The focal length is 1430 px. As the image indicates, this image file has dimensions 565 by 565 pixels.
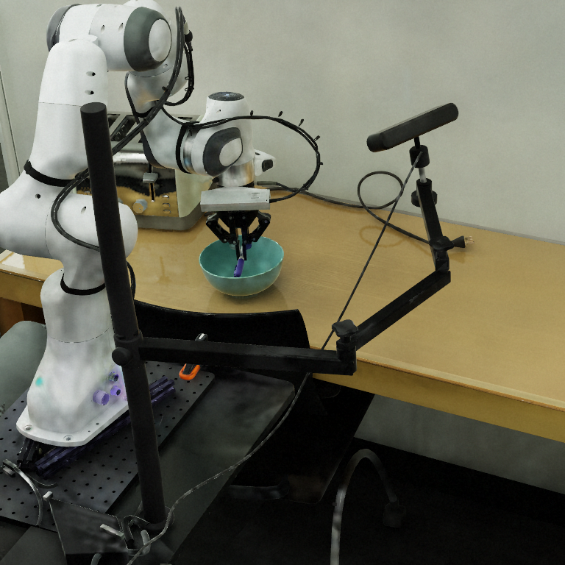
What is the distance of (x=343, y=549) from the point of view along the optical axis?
134.15 inches

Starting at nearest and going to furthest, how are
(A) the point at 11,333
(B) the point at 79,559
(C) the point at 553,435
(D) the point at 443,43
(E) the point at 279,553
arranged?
(B) the point at 79,559, (C) the point at 553,435, (A) the point at 11,333, (D) the point at 443,43, (E) the point at 279,553

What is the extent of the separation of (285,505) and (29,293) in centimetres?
91.6

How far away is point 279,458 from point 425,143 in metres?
0.74

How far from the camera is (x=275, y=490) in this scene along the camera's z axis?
2886 mm

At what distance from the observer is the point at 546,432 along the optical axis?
2.55 meters

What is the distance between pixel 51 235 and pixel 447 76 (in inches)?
41.37

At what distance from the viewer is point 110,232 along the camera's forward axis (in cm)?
196.6

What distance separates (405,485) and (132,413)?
1.58 meters

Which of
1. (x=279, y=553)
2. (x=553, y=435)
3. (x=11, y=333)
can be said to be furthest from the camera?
(x=279, y=553)

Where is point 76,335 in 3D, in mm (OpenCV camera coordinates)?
(-341, 87, 2372)

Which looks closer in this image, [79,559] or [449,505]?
[79,559]

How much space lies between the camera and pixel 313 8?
9.966 ft

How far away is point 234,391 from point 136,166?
2.453 ft

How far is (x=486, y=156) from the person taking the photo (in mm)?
3012

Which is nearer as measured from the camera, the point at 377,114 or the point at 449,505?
the point at 377,114

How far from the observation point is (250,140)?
2.76 metres

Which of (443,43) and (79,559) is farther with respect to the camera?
(443,43)

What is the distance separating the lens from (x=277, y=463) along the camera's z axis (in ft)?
9.71

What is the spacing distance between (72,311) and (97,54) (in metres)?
0.42

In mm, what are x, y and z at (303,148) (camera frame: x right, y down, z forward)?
(47, -302, 3237)

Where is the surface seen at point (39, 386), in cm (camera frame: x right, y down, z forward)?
(-40.7, 17.4, 239.4)

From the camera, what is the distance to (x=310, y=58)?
10.184 feet
